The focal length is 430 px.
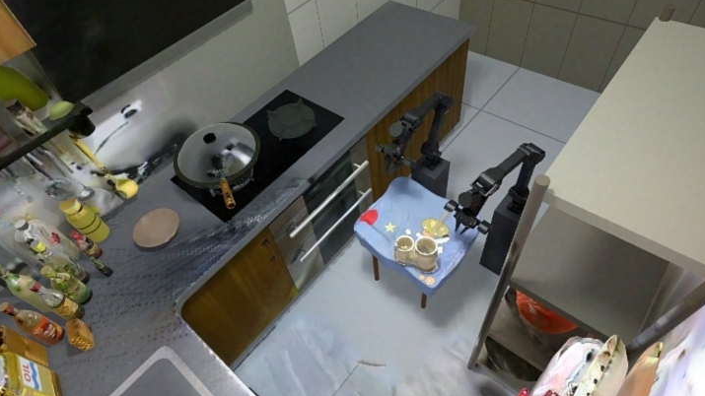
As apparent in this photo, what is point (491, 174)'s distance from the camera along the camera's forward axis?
1544mm

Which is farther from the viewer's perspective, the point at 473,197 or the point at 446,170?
the point at 446,170

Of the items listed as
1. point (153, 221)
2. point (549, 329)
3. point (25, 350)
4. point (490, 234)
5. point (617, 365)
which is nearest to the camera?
point (617, 365)

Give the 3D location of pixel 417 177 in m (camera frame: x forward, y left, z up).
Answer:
(2.202, -0.336, 0.106)

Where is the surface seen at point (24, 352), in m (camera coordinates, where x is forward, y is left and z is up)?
(1.312, 1.023, -0.480)

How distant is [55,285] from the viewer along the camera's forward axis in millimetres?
1412

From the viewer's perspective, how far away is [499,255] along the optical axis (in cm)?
218.8

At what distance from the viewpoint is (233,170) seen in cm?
163.8

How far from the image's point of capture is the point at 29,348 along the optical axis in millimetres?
1346

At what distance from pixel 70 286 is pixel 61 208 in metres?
0.30

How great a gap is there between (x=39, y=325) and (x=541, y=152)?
1842 millimetres

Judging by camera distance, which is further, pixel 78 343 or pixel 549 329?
pixel 549 329

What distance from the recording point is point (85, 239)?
5.168 ft

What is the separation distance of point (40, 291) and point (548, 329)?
1.75 m

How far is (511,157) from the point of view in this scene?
157.7 cm

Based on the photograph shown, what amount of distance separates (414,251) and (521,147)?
57.1 cm

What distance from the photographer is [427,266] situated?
1744 mm
